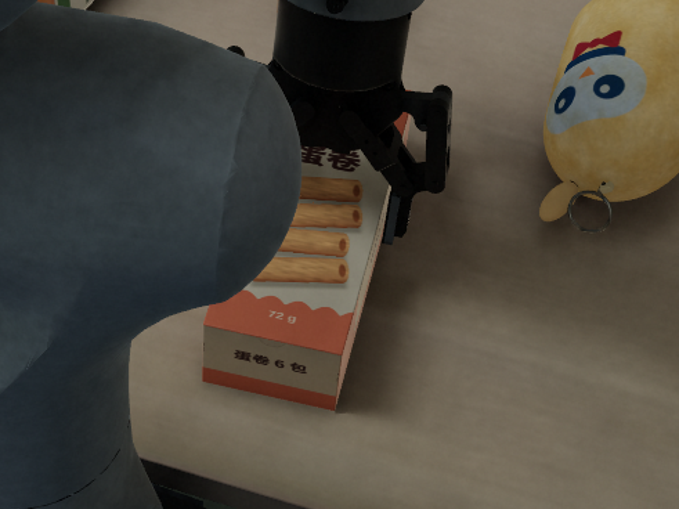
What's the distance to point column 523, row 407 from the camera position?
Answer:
982 mm
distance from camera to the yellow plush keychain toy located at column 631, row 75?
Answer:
1038 mm
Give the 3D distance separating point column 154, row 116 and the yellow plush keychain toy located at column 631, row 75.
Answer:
527 mm
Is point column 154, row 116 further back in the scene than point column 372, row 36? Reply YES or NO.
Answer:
NO
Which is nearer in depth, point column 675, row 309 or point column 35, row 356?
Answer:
point column 35, row 356
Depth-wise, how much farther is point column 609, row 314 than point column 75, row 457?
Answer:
302 mm
